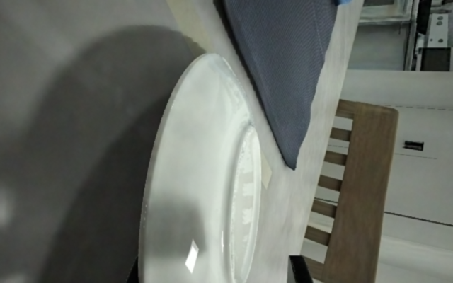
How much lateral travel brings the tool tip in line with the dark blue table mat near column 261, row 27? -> Right by 3.6 cm.
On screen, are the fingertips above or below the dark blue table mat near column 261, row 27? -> Below.
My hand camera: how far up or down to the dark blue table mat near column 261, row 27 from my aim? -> Up by 11.8 cm.
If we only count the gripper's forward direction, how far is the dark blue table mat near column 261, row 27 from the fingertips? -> Approximately 19.6 cm.
